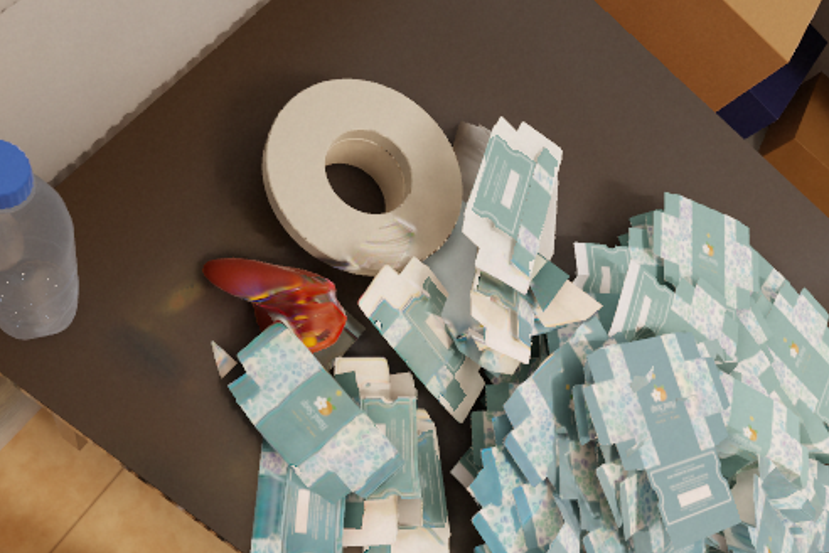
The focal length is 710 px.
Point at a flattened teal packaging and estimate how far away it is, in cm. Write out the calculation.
Position in the image: (295, 528)
Endpoints: (252, 524), (343, 530)
Span in pixels = √((343 − 252)² + (530 − 524)²) = 91 px
Actual span ≈ 6.9 cm
Depth = focal length × actual span ÷ span in pixels = 710 × 6.9 ÷ 91 = 53.8 cm
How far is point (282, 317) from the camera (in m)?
0.55
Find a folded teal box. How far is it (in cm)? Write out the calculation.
Position in the image: (288, 417)
Endpoints: (245, 347), (373, 493)
Span in pixels = √((373 − 245)² + (493 − 347)²) = 194 px
Actual span ≈ 14.8 cm
Depth = focal length × actual span ÷ span in pixels = 710 × 14.8 ÷ 194 = 54.2 cm
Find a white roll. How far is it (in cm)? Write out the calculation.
Position in the image: (368, 154)
Endpoints: (337, 142), (404, 194)
Span in pixels = √((404 − 337)² + (194 − 142)²) = 85 px
Actual span ≈ 7.3 cm
Depth = focal length × actual span ÷ span in pixels = 710 × 7.3 ÷ 85 = 61.0 cm
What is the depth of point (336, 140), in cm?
58.8
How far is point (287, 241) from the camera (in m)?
0.61
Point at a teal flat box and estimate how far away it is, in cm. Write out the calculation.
Position in the image: (674, 427)
Endpoints: (636, 340), (702, 537)
Span in pixels = √((702 − 636)² + (537 − 340)²) = 208 px
Actual span ≈ 16.0 cm
Depth = focal length × actual span ÷ span in pixels = 710 × 16.0 ÷ 208 = 54.6 cm
